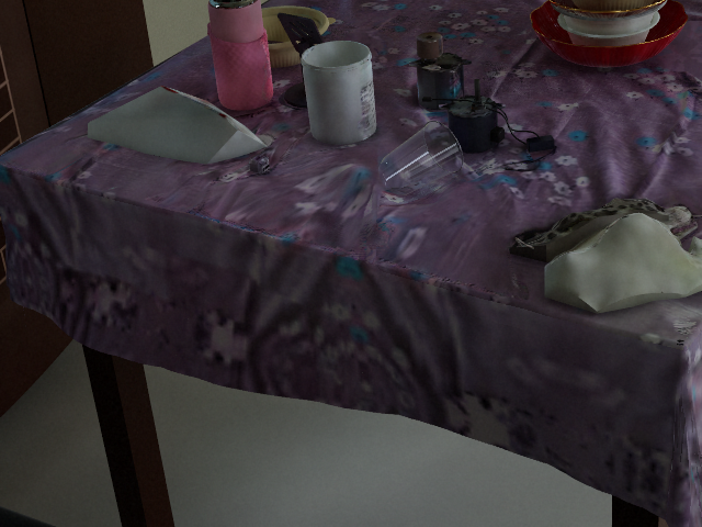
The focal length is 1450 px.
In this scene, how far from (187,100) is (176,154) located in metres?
0.079

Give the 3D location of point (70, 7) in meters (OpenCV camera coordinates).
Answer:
(-0.526, -0.481, 2.726)

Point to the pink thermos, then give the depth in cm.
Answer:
(234, 36), 188.1 cm

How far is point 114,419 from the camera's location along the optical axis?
2.078m

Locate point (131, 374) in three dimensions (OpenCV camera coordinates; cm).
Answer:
(-31.1, 15.7, 205.2)

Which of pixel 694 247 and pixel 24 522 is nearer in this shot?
pixel 694 247

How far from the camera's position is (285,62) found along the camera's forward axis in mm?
2038

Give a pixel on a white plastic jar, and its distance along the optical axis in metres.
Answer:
[331, 81], 1.776 metres

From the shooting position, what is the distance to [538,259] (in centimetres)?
153.5

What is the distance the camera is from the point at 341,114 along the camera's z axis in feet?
5.902

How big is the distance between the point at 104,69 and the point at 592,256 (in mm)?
1604

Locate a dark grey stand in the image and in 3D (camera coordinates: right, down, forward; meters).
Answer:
(304, 42), at (-0.061, -0.291, 1.912)

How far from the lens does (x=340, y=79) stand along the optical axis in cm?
177.4

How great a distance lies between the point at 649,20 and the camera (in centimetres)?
195.3

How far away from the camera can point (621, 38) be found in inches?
76.33

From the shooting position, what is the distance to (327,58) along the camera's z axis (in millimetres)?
1847

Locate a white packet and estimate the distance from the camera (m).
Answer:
(176, 133), 1.837 m

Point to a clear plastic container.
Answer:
(436, 139)

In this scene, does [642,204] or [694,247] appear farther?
[642,204]

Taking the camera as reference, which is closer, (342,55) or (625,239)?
(625,239)

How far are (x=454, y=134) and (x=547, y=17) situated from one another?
1.196 ft

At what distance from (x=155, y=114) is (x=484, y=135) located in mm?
428

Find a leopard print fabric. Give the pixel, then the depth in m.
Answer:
(569,233), 1.533 m
